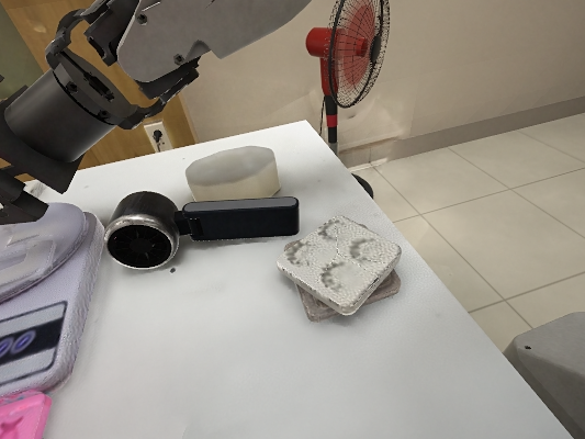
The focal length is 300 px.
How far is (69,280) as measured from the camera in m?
0.26

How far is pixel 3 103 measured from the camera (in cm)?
23.8

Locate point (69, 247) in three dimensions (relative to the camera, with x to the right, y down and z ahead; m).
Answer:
(-0.208, 0.027, 0.282)

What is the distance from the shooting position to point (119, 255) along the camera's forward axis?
26.6cm

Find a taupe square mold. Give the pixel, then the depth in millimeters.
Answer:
[313, 306], 226 millimeters

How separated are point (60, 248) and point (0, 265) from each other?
0.05 metres

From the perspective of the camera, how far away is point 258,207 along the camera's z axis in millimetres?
276

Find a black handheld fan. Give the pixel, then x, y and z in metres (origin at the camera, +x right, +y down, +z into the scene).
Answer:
(126, 235), at (-0.141, 0.014, 0.257)

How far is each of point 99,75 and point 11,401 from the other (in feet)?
0.83

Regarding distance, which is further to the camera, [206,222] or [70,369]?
[206,222]

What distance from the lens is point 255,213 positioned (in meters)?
0.28

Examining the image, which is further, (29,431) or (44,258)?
(44,258)

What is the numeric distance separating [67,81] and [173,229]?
13.4 centimetres

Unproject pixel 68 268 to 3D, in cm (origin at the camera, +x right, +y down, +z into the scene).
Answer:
(-20.2, 4.5, 27.1)

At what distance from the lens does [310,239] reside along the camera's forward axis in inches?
10.25

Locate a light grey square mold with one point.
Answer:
[327,257]

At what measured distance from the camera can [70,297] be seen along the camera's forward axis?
0.25 m

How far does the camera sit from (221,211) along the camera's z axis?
274 mm

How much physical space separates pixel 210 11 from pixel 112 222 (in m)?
0.18

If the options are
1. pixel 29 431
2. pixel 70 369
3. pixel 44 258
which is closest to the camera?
pixel 29 431
